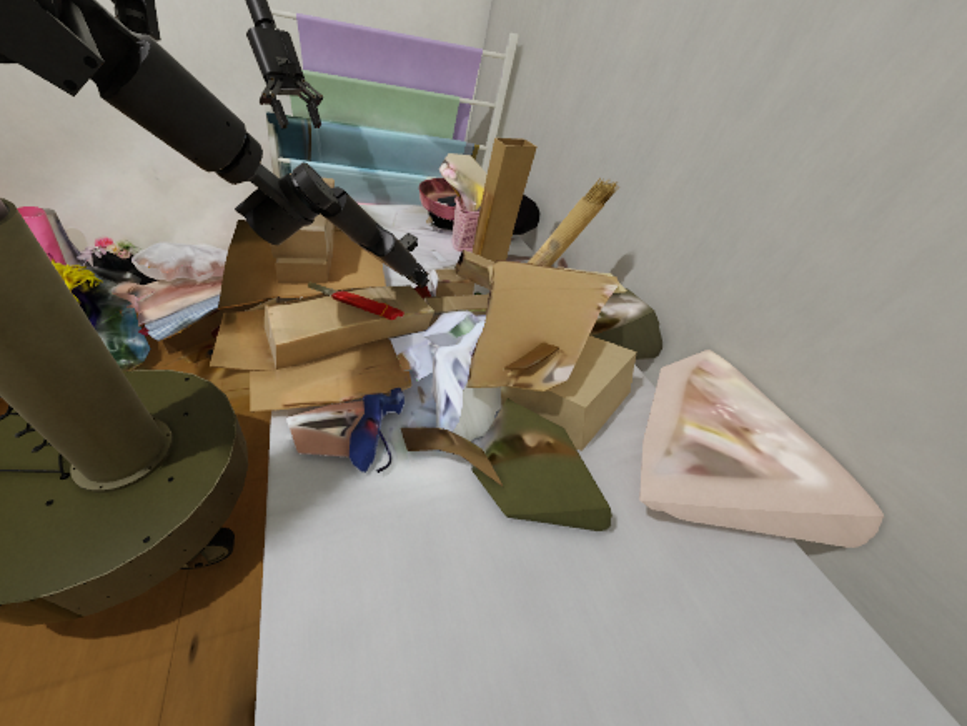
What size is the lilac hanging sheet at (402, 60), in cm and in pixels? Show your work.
Physical span: about 58.0 cm
Edges: (299, 41), (477, 75)
Span in the image = sqrt((477 - 299)^2 + (75 - 41)^2) = 181 px
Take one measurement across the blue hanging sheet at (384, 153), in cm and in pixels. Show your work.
Physical span: about 14.2 cm
Edges: (382, 169), (388, 130)
Span in the image = sqrt((388 - 382)^2 + (169 - 130)^2) = 39 px
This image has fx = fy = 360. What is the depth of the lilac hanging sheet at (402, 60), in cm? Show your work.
Depth = focal length * physical span / span in the image = 360 * 58.0 / 181 = 115.4 cm
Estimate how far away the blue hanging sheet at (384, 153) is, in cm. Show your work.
Depth = focal length * physical span / span in the image = 360 * 14.2 / 39 = 131.1 cm
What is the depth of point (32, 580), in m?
0.67
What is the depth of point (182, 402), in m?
0.99
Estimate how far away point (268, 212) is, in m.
0.44
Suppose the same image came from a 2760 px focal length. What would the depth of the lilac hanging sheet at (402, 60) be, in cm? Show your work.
Depth = focal length * physical span / span in the image = 2760 * 58.0 / 181 = 884.4 cm
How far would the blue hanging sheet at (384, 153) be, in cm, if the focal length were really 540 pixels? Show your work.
Depth = focal length * physical span / span in the image = 540 * 14.2 / 39 = 196.6 cm
